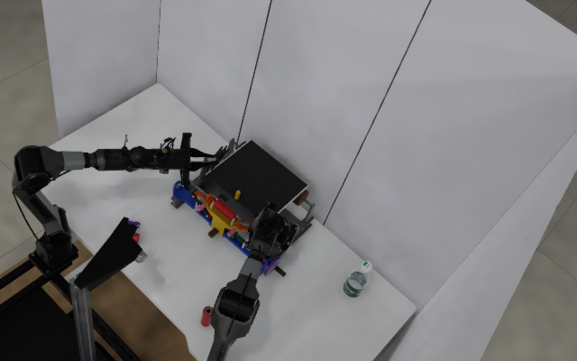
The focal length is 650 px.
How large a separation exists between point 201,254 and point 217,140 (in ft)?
1.475

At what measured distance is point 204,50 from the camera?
2.067 m

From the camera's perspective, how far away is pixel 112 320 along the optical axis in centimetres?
258.4

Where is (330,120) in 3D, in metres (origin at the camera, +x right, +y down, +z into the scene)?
(0.118, -0.169, 1.841)

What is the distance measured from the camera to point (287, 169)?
2.039m

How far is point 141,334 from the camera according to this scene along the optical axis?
8.456ft

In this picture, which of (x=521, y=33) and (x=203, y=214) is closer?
(x=521, y=33)

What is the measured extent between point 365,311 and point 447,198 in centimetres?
49.2

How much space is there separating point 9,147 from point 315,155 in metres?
1.658

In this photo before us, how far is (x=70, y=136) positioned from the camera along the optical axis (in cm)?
214.0

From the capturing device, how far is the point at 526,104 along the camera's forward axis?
4.551ft

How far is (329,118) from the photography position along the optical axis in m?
1.839

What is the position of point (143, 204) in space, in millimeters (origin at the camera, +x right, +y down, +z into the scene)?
(-453, 75, 2049)

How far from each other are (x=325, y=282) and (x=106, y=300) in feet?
3.454

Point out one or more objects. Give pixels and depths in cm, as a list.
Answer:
- wheel (275, 263): 191.8 cm
- yellow bracket (224, 223): 193.2 cm
- clear water bottle (360, 273): 189.1 cm

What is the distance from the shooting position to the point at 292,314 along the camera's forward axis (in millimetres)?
1935

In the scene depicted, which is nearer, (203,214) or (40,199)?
(40,199)

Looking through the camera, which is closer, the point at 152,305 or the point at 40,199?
the point at 40,199
